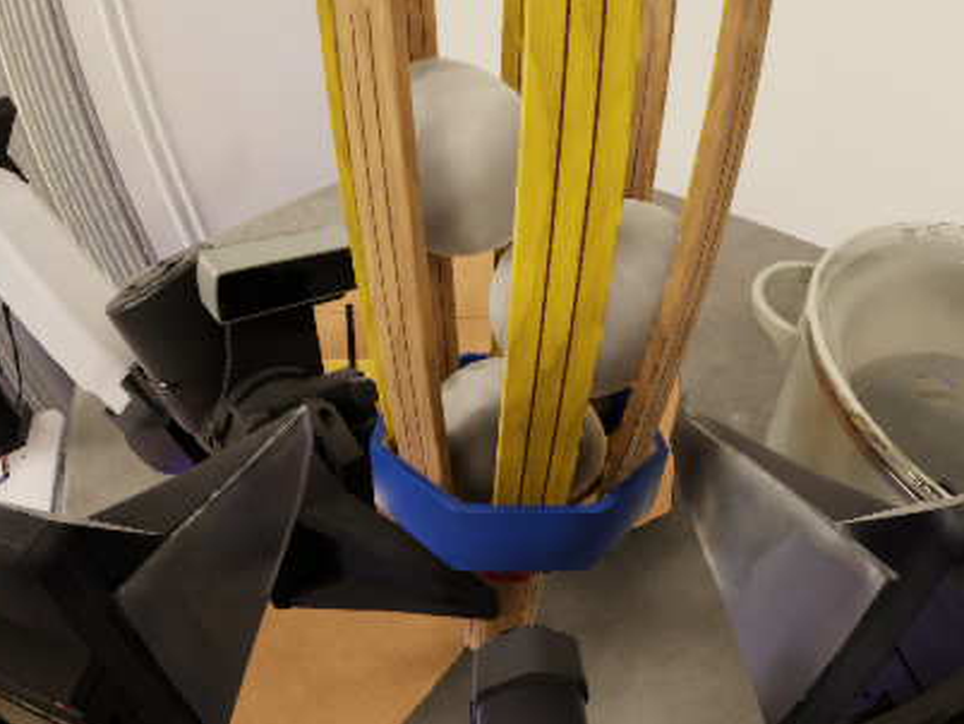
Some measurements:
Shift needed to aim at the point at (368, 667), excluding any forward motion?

48 millimetres left, 142 millimetres down

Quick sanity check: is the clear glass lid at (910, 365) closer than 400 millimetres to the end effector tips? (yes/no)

Yes

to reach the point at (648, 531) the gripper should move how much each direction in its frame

100 millimetres right, 155 millimetres down, 117 millimetres forward

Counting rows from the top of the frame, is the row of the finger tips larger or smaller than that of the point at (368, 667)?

Smaller

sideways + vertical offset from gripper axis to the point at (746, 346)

219 millimetres right, 100 millimetres down

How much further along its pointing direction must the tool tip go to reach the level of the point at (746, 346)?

Approx. 253 millimetres

